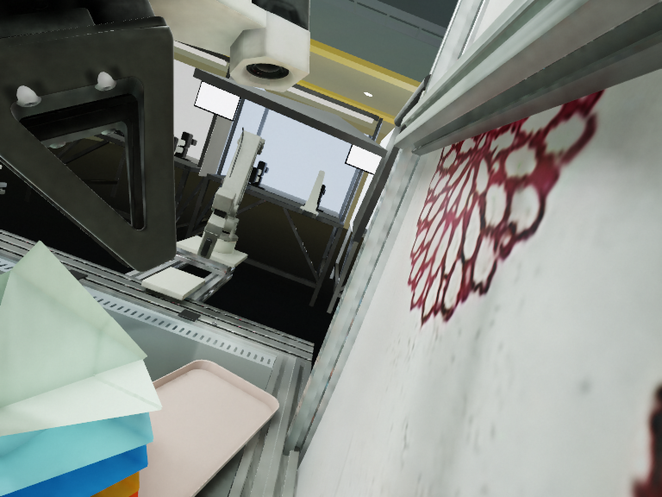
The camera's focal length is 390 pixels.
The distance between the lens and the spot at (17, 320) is 18.3cm.
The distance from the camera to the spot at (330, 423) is 37.1cm.
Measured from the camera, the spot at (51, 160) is 11.9cm away.
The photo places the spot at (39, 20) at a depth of 11.0cm.
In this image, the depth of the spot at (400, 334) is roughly 25.1cm.
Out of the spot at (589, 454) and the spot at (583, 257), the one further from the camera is the spot at (583, 257).
